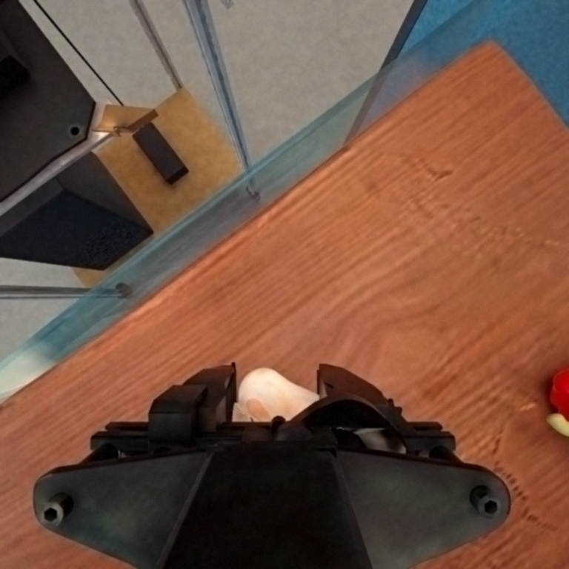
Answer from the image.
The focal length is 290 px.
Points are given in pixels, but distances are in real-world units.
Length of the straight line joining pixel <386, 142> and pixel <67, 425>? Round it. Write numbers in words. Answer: Twenty-five centimetres
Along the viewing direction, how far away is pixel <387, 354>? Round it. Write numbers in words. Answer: Seventeen centimetres
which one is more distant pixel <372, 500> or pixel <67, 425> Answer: Pixel <67, 425>
